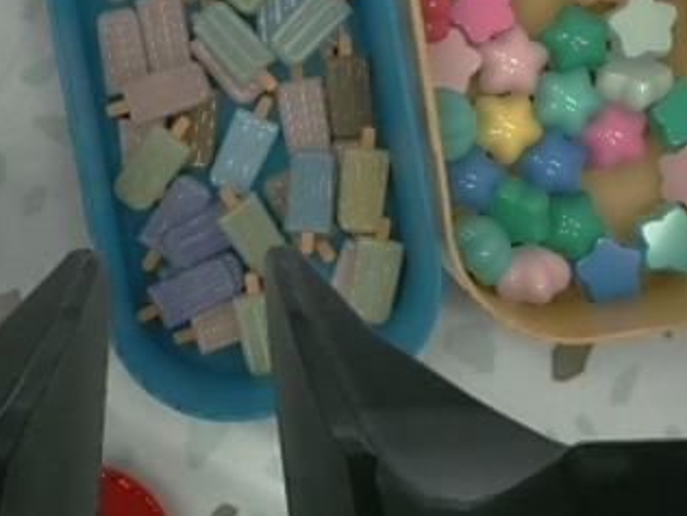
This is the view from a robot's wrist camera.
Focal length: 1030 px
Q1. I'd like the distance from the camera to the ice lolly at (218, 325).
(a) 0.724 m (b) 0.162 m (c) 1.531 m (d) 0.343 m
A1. (d) 0.343 m

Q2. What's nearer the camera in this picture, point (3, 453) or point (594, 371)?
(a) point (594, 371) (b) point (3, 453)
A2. (b) point (3, 453)

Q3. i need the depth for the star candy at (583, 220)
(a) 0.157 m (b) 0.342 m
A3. (b) 0.342 m

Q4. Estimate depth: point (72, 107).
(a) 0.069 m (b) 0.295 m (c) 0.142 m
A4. (b) 0.295 m

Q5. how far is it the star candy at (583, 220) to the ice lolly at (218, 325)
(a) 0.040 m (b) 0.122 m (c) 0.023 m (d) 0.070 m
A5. (b) 0.122 m

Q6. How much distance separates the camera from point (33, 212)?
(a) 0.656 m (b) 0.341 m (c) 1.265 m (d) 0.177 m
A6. (b) 0.341 m

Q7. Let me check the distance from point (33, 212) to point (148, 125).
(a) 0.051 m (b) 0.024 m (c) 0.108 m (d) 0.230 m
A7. (a) 0.051 m

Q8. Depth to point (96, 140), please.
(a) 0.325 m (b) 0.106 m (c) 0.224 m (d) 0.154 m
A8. (a) 0.325 m

